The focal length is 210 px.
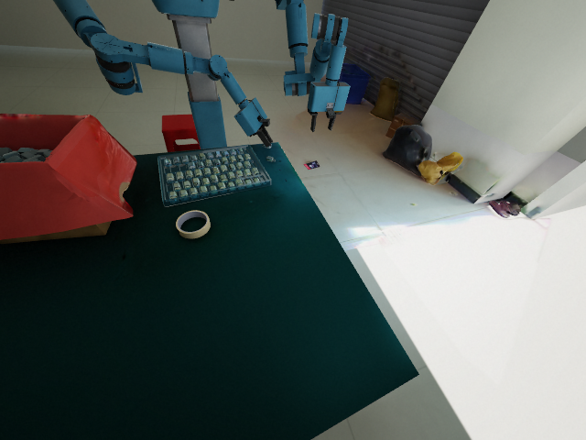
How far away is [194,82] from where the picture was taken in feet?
2.998

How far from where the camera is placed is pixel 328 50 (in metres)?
0.708

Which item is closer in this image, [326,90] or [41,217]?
[41,217]

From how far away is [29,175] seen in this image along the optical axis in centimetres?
40.4

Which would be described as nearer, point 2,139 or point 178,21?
point 2,139

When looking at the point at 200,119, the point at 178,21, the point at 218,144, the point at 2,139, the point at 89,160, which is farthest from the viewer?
the point at 218,144

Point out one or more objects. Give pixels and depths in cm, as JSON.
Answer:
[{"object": "blue-grey compartmented tray", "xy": [167, 190], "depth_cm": 68.7}, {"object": "masking tape roll", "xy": [196, 235], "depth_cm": 57.8}]

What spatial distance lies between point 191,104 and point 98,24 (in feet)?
1.175

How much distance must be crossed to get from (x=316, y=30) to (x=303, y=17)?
293 mm

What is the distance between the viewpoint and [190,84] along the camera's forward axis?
35.98 inches

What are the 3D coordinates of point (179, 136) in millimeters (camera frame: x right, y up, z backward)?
(-841, 618, -1533)

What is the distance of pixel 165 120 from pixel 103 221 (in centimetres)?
140.7

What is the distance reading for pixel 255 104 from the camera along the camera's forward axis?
0.805m

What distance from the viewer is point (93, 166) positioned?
49.7 cm

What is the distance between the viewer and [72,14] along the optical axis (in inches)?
23.90

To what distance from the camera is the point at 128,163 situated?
24.51 inches

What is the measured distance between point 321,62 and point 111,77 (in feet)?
2.226

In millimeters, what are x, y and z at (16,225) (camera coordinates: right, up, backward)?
(-574, -10, -431)
